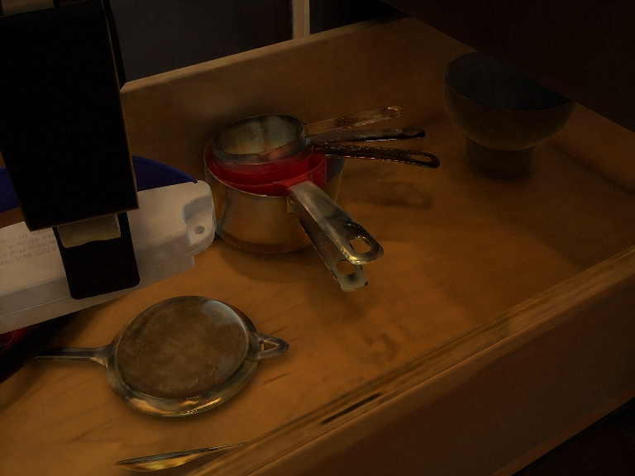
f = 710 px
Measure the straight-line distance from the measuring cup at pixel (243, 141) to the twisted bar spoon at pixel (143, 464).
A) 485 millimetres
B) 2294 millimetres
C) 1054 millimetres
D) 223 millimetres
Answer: D)
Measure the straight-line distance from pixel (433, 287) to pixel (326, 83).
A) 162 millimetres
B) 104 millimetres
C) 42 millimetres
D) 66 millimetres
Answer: A)
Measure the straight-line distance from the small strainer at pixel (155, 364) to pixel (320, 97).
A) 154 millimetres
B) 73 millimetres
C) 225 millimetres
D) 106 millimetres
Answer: C)
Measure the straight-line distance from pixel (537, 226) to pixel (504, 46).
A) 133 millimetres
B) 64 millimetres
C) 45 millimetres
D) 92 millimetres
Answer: A)
